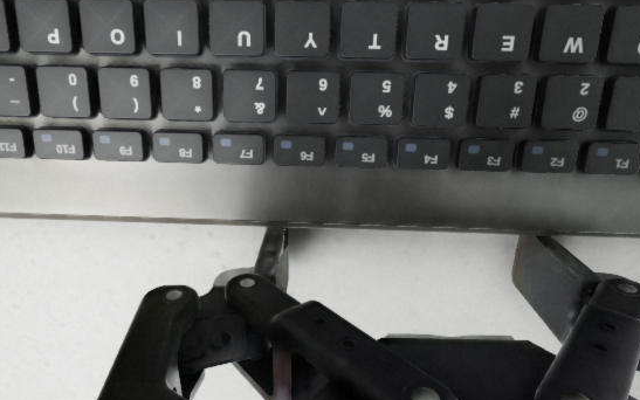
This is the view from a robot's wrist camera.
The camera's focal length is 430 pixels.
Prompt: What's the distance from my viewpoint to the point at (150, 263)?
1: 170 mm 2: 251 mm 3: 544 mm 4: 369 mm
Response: 1

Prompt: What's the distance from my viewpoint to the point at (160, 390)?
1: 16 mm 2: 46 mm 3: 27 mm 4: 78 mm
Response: 4

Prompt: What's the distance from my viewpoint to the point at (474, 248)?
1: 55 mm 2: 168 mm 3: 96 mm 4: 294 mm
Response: 2

